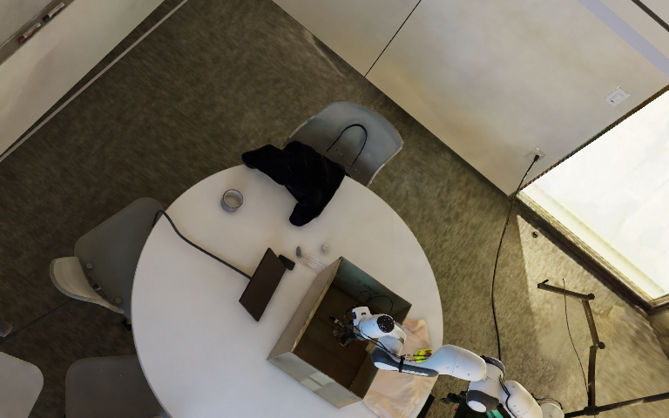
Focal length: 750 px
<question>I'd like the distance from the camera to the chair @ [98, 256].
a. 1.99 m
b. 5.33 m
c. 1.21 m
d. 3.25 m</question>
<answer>d</answer>
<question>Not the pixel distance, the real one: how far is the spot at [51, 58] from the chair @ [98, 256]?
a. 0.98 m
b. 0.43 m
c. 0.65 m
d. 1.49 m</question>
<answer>a</answer>
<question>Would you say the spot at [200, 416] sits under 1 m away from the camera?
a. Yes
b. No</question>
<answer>b</answer>
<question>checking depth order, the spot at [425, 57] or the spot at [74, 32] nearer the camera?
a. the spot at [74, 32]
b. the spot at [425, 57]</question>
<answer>a</answer>
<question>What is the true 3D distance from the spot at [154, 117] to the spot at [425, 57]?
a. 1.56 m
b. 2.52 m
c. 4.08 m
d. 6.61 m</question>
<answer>a</answer>
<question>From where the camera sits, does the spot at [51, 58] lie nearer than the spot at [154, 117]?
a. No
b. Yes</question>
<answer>b</answer>
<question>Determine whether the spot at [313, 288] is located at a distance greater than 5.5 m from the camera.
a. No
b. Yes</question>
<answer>a</answer>
